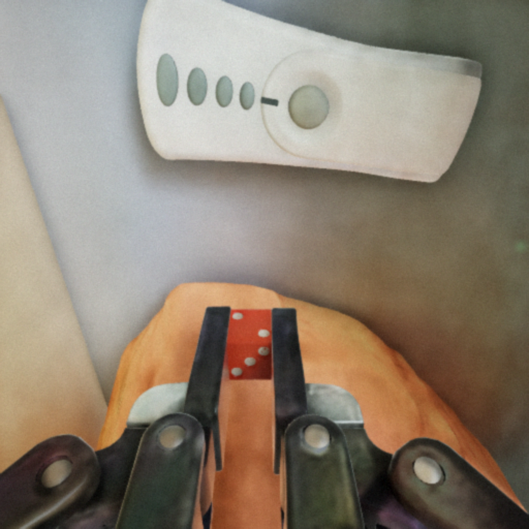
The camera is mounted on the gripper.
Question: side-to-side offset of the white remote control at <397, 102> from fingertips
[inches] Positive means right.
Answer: +2.1

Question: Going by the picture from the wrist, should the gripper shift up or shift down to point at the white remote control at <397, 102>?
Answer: up

